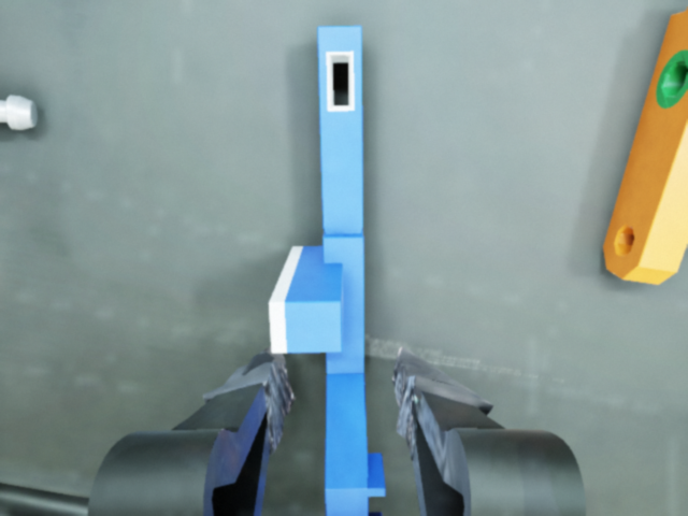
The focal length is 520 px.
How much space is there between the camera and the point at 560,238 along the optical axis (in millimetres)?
172

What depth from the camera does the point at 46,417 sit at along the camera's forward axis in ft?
0.626

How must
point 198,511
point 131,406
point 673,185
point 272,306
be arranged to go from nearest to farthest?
point 198,511
point 272,306
point 673,185
point 131,406

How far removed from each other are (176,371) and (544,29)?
0.166 metres

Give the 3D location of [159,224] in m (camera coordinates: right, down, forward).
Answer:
(-0.061, -0.011, 0.172)

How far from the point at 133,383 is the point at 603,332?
0.552 feet

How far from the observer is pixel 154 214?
171 millimetres

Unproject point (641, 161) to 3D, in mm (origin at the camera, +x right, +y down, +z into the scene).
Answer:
(91, -29, 157)

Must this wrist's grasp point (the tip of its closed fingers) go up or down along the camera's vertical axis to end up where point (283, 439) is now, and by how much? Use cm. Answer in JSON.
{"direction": "down", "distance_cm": 3.2}

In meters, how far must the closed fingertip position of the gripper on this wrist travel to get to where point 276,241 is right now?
0.048

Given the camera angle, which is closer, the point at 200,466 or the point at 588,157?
the point at 200,466

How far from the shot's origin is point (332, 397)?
158mm

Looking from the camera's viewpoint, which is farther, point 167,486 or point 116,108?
point 116,108

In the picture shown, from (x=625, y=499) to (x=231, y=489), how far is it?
0.158 m

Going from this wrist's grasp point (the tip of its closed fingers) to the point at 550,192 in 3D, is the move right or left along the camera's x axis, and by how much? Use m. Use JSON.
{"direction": "right", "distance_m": 0.067}

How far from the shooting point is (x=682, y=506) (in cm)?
20.0

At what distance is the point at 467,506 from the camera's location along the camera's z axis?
0.087 m

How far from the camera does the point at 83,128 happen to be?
0.164 metres

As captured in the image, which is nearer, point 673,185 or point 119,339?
point 673,185

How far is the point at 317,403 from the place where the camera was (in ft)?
0.619

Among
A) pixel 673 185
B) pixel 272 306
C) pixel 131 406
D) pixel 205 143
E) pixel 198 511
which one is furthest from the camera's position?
pixel 131 406

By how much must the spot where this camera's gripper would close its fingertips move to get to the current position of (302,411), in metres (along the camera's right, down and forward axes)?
(-0.015, 0.021, 0.025)

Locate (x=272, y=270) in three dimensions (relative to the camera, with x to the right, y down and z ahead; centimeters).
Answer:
(-2.4, 0.4, 17.6)

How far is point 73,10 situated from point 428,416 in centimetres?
15.4

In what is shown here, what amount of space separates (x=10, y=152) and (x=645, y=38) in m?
0.201

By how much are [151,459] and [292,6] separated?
0.423 ft

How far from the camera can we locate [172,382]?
0.187 metres
